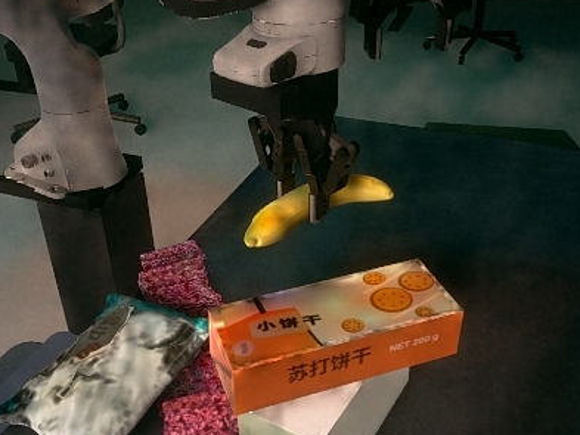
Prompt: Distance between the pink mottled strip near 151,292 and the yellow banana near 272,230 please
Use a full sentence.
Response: The yellow banana near 272,230 lies at a distance from the pink mottled strip near 151,292 of about 31 cm.

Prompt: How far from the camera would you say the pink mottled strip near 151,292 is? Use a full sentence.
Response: The pink mottled strip near 151,292 is at a depth of 88 cm.

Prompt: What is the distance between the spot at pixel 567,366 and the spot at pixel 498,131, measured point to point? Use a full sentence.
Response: A straight line from the spot at pixel 567,366 to the spot at pixel 498,131 would be 117 cm long.

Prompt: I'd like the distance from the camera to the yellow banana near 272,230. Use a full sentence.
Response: The distance from the camera to the yellow banana near 272,230 is 64 cm.

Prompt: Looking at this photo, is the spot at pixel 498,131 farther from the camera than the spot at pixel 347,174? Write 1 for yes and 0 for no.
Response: 1

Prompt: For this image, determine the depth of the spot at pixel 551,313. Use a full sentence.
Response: From where the picture was taken, the spot at pixel 551,313 is about 83 cm away.

